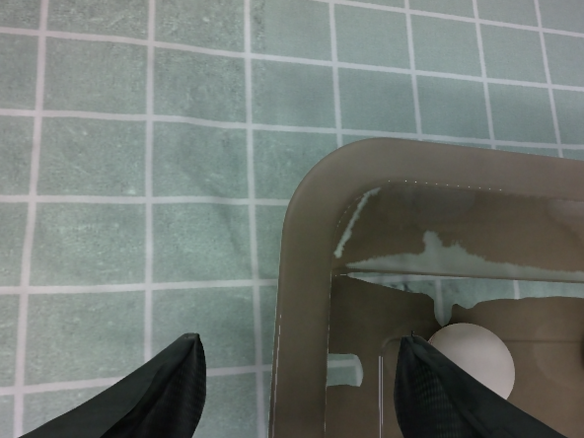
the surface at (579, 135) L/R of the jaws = Right
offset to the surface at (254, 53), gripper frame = 2.8 centimetres to the left / 9.4 centimetres up / 13.8 centimetres forward
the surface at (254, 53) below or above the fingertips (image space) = Above
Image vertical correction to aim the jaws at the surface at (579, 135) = Up
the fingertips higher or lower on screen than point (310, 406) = Higher
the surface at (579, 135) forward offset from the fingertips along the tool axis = 17.0 centimetres
